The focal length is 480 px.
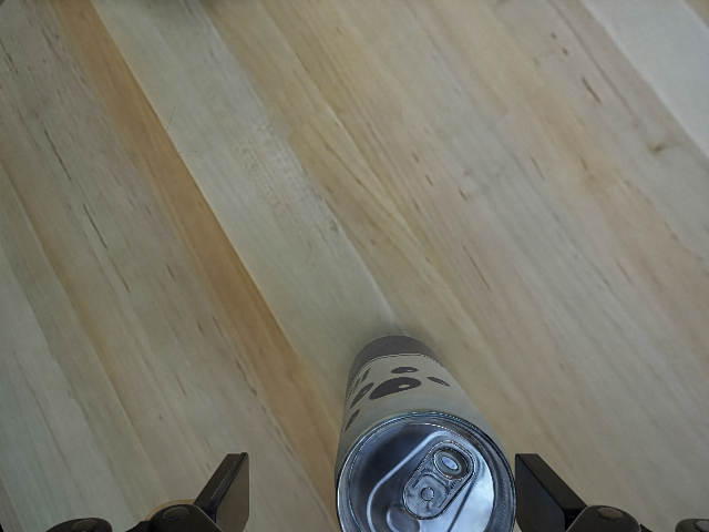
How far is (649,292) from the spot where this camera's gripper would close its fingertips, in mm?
163

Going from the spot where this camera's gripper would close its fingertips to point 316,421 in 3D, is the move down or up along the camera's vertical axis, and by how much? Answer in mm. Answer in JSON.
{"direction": "down", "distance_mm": 24}

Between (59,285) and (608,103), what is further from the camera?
(59,285)

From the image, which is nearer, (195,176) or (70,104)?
(195,176)

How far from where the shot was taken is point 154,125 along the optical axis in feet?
1.062

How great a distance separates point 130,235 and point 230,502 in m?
0.250

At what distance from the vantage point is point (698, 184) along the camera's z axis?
22.6 centimetres

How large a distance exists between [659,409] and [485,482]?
0.148 metres

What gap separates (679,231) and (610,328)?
56mm

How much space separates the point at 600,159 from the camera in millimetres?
239

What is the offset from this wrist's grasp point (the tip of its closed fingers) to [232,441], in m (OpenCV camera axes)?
(-0.085, 0.042, 0.141)

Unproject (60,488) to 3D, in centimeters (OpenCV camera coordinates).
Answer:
(-21.7, 16.4, 35.4)

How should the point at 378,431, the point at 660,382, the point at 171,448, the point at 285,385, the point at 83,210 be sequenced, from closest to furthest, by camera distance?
the point at 378,431, the point at 660,382, the point at 285,385, the point at 171,448, the point at 83,210

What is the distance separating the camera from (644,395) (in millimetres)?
234

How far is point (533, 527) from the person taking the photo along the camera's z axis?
13.7 centimetres

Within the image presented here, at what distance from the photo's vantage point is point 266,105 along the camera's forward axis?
0.297 meters

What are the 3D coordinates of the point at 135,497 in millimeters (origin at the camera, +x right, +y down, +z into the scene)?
(-152, 160, 332)

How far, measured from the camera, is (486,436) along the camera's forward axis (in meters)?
0.130

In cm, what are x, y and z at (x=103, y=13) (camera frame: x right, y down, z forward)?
(-17.6, -17.7, 33.6)

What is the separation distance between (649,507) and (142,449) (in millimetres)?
306

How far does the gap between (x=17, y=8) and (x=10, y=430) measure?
12.67 inches

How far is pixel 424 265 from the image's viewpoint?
0.877ft

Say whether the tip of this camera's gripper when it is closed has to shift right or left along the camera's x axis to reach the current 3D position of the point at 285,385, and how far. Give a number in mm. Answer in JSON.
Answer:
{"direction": "left", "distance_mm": 49}

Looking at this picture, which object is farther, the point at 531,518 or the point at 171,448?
the point at 171,448

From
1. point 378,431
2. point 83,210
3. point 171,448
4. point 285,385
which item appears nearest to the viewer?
point 378,431

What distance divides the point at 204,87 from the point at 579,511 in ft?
0.995

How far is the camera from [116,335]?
1.101ft
